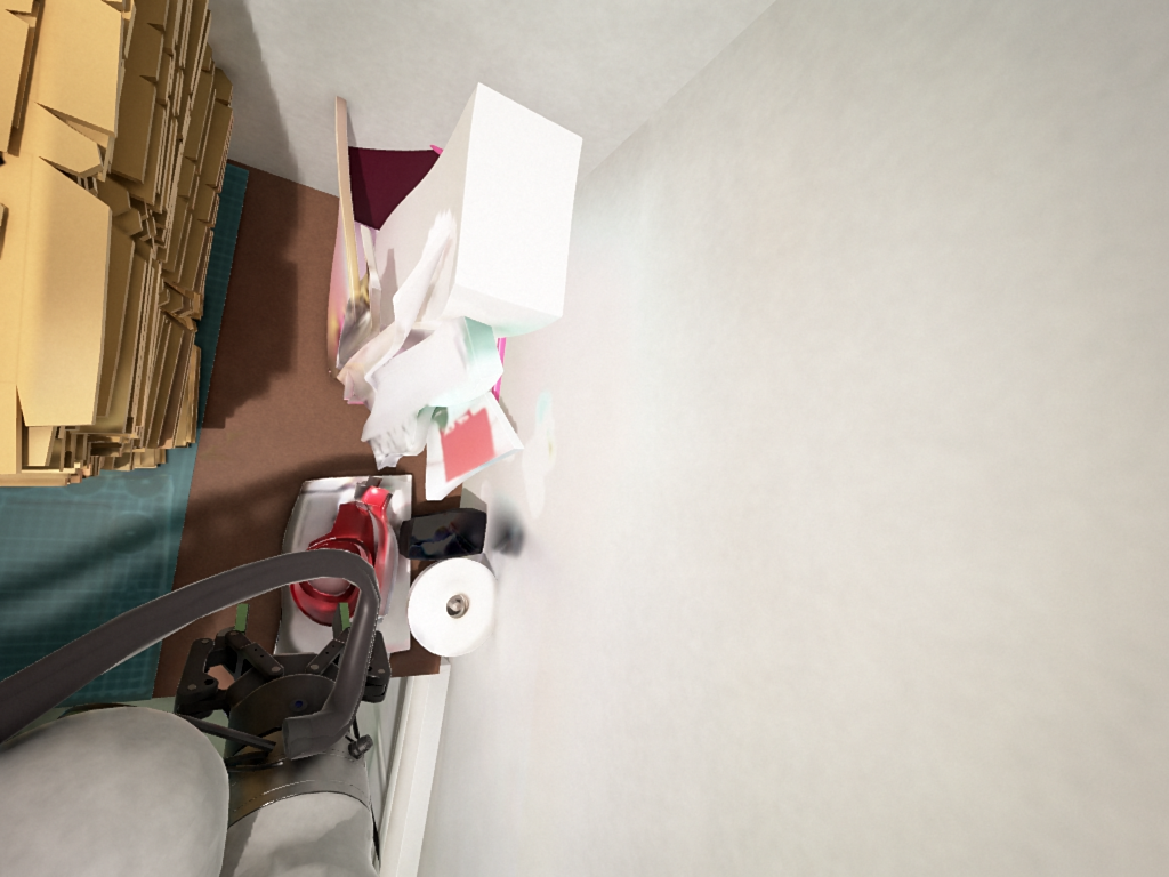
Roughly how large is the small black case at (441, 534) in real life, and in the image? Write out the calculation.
Physical size ≈ 10.7 cm
Opposite edges: (399, 534), (485, 534)
Size in pixels = 485 - 399 = 86 px
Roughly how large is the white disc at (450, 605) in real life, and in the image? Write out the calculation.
Physical size ≈ 10.9 cm
Opposite edges: (447, 656), (454, 558)
Size in pixels = √((454 - 447)² + (656 - 558)²) = 98 px
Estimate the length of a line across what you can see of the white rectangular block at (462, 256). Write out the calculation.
Physical size ≈ 34.6 cm
Opposite edges: (425, 467), (493, 90)
Size in pixels = √((493 - 425)² + (467 - 90)²) = 383 px
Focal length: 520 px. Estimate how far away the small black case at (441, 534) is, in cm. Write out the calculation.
Distance = focal length · physical size / size in pixels = 520 · 10.7 / 86 = 64.7 cm
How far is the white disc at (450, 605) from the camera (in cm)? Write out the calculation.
Distance = focal length · physical size / size in pixels = 520 · 10.9 / 98 = 57.8 cm
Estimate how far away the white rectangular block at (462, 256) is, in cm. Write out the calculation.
Distance = focal length · physical size / size in pixels = 520 · 34.6 / 383 = 47.0 cm
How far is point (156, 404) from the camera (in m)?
0.441
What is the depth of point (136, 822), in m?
0.173
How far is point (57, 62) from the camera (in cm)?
24.3
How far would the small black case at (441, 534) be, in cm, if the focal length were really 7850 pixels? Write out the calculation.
Distance = focal length · physical size / size in pixels = 7850 · 10.7 / 86 = 976.7 cm
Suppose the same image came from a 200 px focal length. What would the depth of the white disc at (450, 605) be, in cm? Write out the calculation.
Distance = focal length · physical size / size in pixels = 200 · 10.9 / 98 = 22.2 cm
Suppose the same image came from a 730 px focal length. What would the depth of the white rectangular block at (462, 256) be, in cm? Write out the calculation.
Distance = focal length · physical size / size in pixels = 730 · 34.6 / 383 = 65.9 cm
